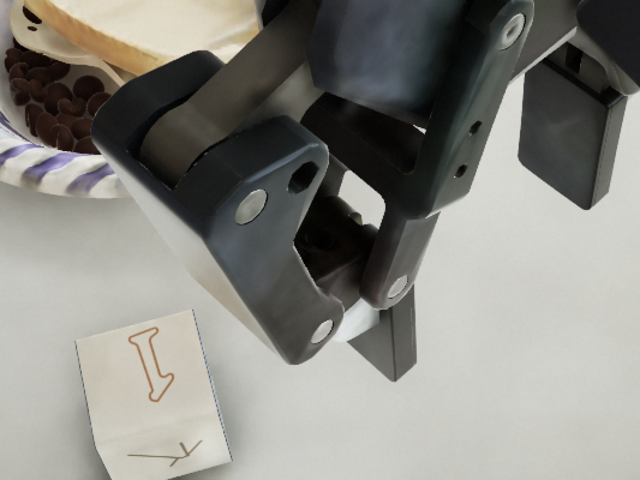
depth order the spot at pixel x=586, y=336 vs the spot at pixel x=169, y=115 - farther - the spot at pixel x=586, y=336
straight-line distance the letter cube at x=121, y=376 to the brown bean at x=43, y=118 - 4.1 inches
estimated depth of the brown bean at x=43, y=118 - 14.9 inches
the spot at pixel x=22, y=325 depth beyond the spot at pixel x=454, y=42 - 6.3 inches
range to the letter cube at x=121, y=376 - 12.1 inches
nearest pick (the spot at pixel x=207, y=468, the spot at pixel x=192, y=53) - the spot at pixel x=192, y=53
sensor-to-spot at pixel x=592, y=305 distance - 13.5 inches
